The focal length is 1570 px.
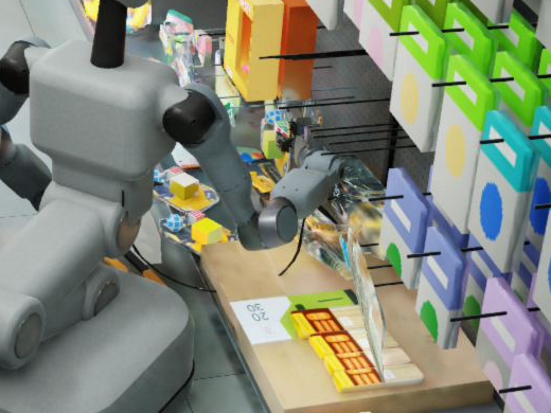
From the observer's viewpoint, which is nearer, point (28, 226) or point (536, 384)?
point (536, 384)

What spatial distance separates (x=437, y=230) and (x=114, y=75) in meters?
0.861

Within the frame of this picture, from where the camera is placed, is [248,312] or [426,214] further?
[248,312]

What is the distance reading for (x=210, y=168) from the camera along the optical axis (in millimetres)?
3434

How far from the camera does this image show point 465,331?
12.017 ft

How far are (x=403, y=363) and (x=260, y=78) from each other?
0.806 metres

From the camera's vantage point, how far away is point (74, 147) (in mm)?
3435

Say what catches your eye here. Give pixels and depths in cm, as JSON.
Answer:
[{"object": "thin flat pack", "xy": [365, 285], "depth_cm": 343.6}]

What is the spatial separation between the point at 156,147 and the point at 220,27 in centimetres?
175.5

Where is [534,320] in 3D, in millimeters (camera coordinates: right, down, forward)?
(443, 195, 2677)

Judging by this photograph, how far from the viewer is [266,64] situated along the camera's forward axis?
380.6cm

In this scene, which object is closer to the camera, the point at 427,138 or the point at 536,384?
the point at 536,384

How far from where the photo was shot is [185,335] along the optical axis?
3550 mm

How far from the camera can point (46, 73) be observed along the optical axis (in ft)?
11.118

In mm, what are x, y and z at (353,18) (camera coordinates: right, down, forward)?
(164, -395, 3290)

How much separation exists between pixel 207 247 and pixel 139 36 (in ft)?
4.380

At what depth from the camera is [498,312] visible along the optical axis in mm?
2709

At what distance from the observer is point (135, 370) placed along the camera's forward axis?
3.388 m
